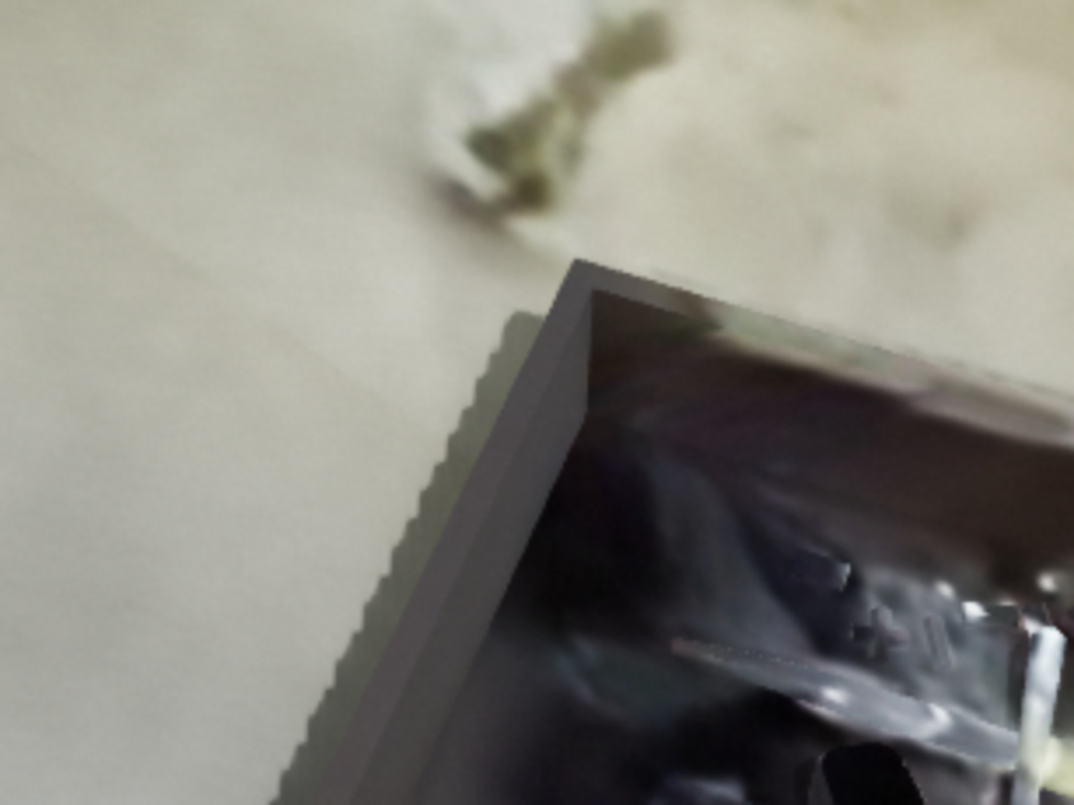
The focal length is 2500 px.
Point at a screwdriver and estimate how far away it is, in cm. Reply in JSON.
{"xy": [883, 705], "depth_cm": 95.2}
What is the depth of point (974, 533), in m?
1.016
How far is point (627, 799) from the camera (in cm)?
94.0
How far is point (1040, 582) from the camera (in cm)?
100.3
